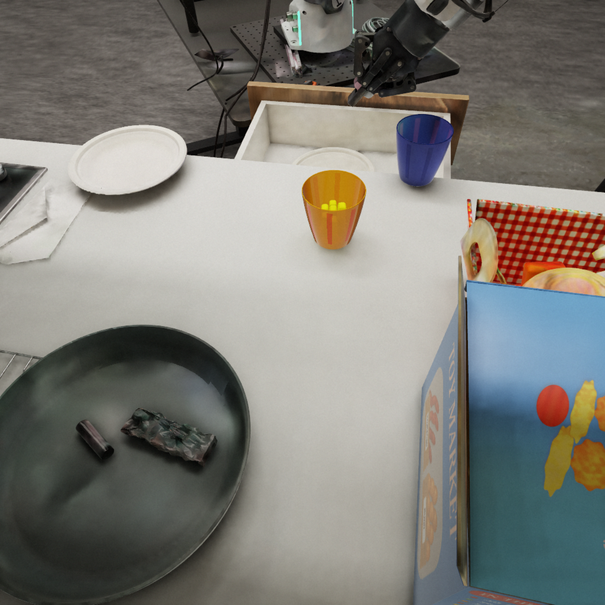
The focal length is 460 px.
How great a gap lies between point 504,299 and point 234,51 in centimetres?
114.3

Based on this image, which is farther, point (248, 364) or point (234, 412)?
point (248, 364)

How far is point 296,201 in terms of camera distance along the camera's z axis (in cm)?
68.0

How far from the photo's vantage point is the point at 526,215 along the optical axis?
0.51 m

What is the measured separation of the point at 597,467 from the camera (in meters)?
0.27

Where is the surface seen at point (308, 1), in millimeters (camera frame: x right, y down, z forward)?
(15, -707, 1089)

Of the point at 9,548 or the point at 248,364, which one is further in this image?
the point at 248,364

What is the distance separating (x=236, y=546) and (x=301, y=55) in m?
1.21

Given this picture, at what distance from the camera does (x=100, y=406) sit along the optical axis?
0.48 metres

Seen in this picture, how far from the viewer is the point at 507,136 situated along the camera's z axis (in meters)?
2.27

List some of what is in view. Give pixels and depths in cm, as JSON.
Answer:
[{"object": "paper plate", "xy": [153, 148], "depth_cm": 75.4}, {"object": "folded cloth", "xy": [18, 244], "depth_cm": 63.8}, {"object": "dark blue plastic cup", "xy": [426, 152], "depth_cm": 62.9}, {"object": "orange plastic cup", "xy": [322, 228], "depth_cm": 57.6}]

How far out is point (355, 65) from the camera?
71.6cm

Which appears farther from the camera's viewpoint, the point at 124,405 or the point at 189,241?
the point at 189,241

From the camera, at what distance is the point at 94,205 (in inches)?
27.12

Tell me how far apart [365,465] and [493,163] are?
2.05m

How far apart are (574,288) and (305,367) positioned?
268mm

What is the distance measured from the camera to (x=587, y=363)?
302 mm

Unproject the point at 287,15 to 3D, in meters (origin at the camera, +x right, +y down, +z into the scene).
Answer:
(-0.038, -0.729, 1.176)
